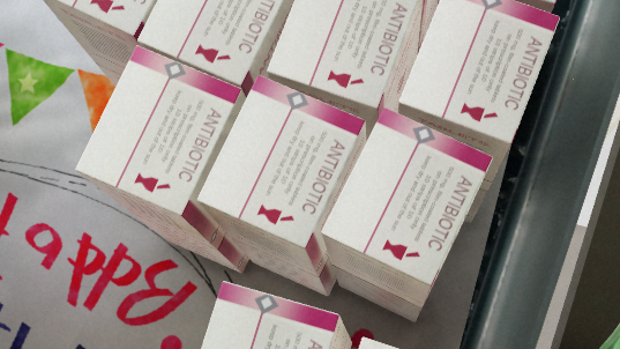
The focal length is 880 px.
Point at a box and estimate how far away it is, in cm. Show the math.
Pixel: (417, 169)
Edge pixels: (347, 179), (458, 232)
Span in pixels = √((458 − 347)² + (232 − 179)²) = 123 px
Physical span ≈ 5.8 cm
Distance = focal length × physical span / span in pixels = 880 × 5.8 / 123 = 41.5 cm
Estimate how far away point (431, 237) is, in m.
0.41
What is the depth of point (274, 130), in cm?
42.1
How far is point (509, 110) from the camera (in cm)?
41.9
